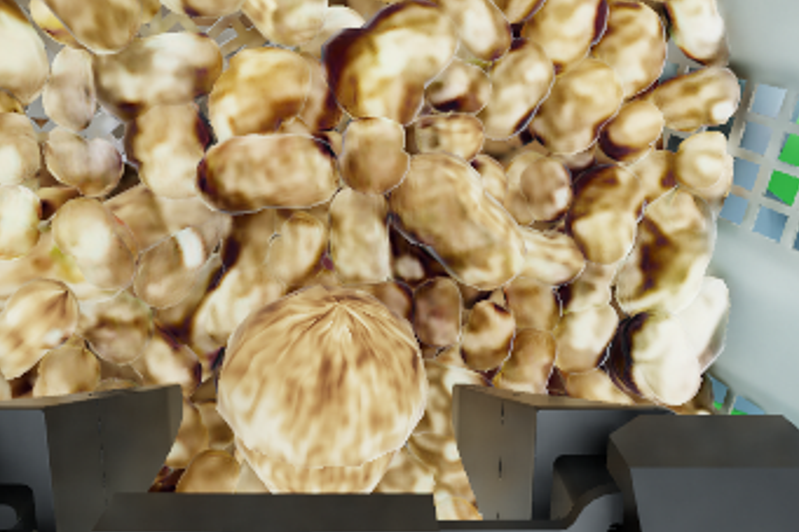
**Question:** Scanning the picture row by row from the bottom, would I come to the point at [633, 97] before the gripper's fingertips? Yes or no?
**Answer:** No

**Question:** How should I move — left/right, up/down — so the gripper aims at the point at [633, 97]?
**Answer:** Right 11.9 centimetres and up 7.8 centimetres

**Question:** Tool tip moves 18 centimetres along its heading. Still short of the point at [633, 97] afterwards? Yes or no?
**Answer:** No

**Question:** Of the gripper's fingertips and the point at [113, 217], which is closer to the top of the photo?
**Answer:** The point at [113, 217]

